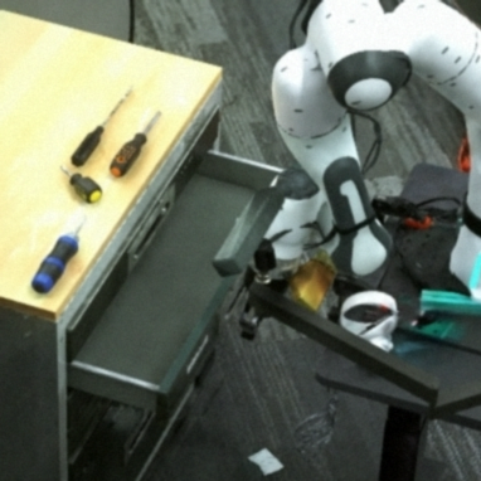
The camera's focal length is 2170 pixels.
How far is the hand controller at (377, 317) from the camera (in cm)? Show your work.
Real size ≈ 8.9 cm
Edge pixels: (346, 300), (395, 327)
Size in pixels = √((395 − 346)² + (327 − 300)²) = 56 px
Distance = focal length × real size ÷ size in pixels = 2170 × 8.9 ÷ 56 = 344.9 cm
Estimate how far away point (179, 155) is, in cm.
376.2
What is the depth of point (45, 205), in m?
3.556
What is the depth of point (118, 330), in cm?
365.2
